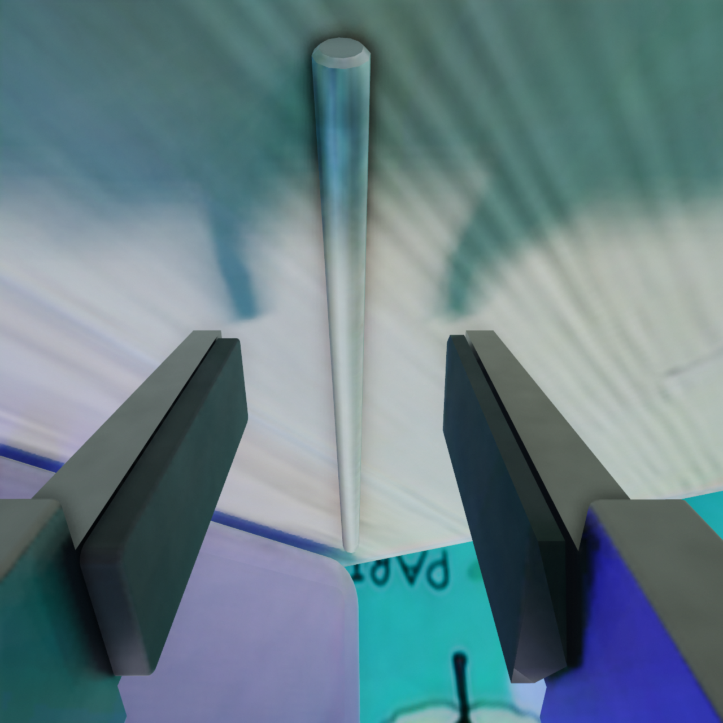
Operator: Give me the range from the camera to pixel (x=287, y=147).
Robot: From the lens, pixel (x=287, y=147) is about 68 millimeters away.
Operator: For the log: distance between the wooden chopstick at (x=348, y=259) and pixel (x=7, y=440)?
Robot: The real-world distance between the wooden chopstick at (x=348, y=259) and pixel (x=7, y=440) is approximately 114 millimeters.
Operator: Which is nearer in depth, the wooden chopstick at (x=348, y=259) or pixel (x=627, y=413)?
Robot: Of pixel (x=627, y=413) and the wooden chopstick at (x=348, y=259), the one nearer the lens is the wooden chopstick at (x=348, y=259).
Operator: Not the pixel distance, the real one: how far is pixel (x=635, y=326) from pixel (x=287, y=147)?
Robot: Straight-line distance, pixel (x=635, y=326) to pixel (x=287, y=147): 73 millimeters.
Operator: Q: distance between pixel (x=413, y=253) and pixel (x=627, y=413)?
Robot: distance from pixel (x=413, y=253) to pixel (x=627, y=413) is roughly 77 millimeters
